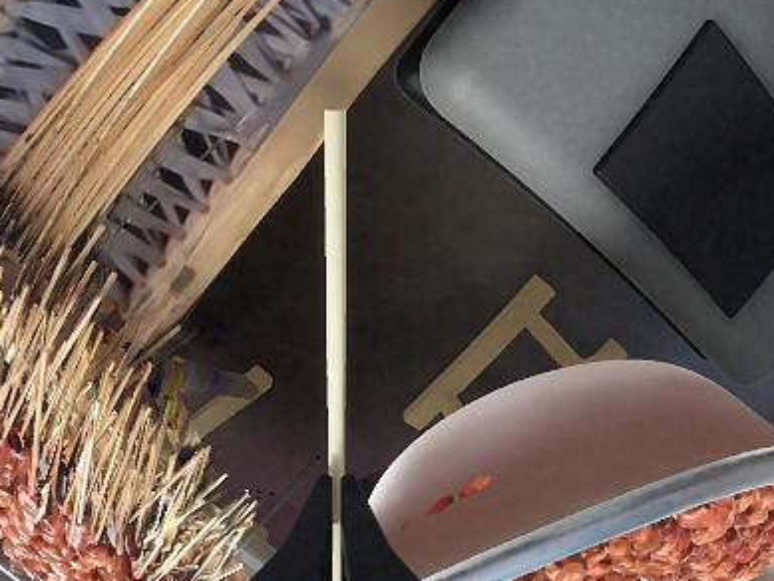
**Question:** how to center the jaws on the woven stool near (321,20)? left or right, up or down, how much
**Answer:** 0.009 meters to the left and 0.114 meters up to line up with the woven stool near (321,20).

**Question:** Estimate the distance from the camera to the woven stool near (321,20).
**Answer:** That's 0.262 meters.

